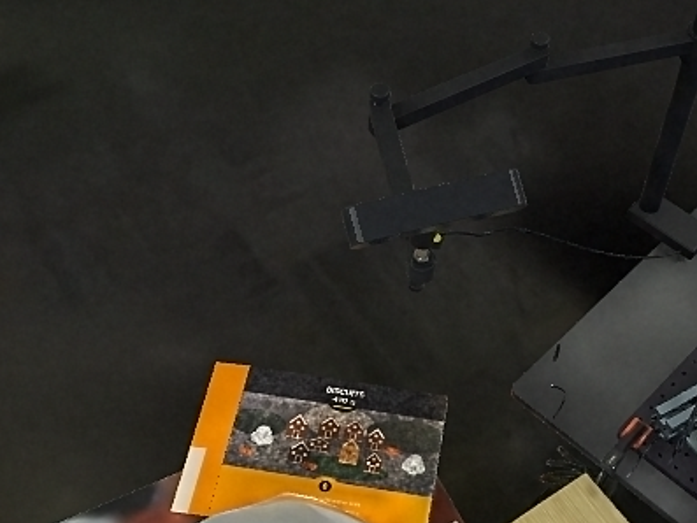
If you measured from the camera, would the spot at pixel (81, 293) or the spot at pixel (683, 55) be closer? Reply in plain English.
The spot at pixel (683, 55) is closer to the camera.
If you measured from the camera, would the spot at pixel (318, 327) or the spot at pixel (283, 386) be closer? Reply in plain English.
The spot at pixel (283, 386) is in front.
What is the distance between the camera and the spot at pixel (518, 386)? Reply in plain English.
1.53 m, roughly.
What's the length of the vector from the spot at pixel (283, 386) to the spot at pixel (415, 376)? Reply in plain English.
roughly 0.76 m
Quick one: depth of the spot at pixel (415, 376)? Reply in plain English.
The camera is 2.39 m from the spot at pixel (415, 376).
